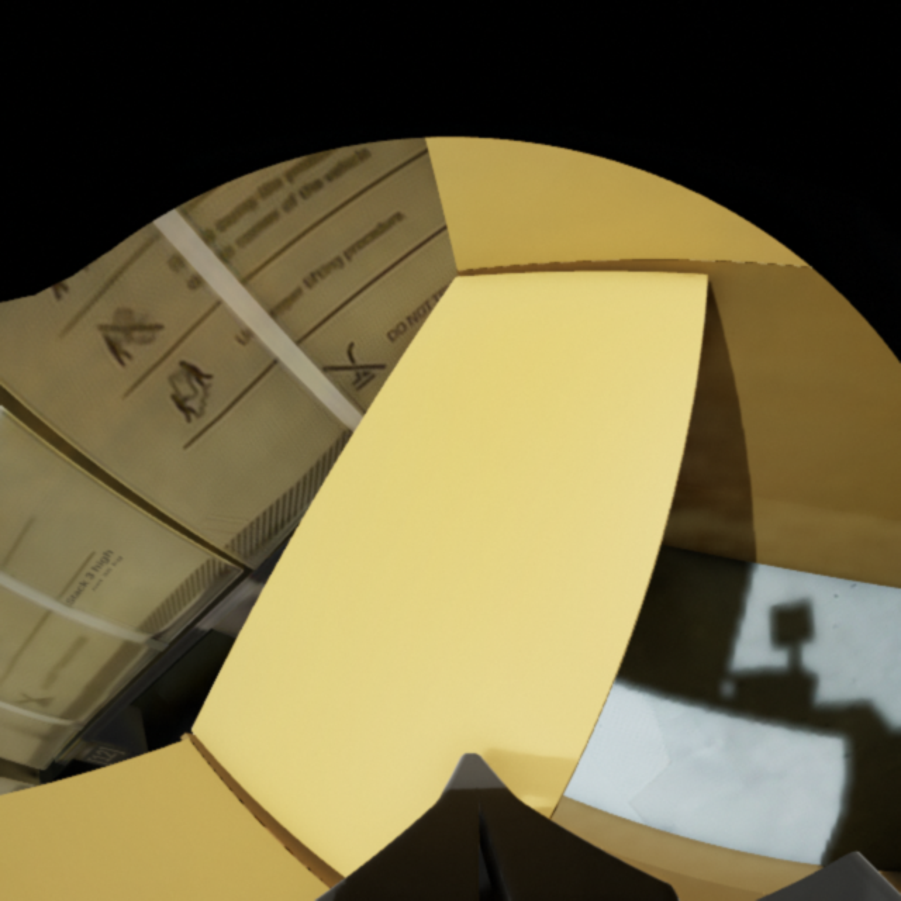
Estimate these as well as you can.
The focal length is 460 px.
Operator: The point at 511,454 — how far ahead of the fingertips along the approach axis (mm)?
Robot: 60 millimeters.
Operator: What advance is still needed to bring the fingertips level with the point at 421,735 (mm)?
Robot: 14 millimeters.
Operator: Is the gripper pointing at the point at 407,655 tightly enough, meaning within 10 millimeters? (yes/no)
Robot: No.
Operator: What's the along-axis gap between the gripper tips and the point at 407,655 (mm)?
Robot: 31 millimeters.
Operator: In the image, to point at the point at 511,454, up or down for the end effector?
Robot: Up.
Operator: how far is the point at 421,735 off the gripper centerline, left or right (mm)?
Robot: Left 13 millimeters.
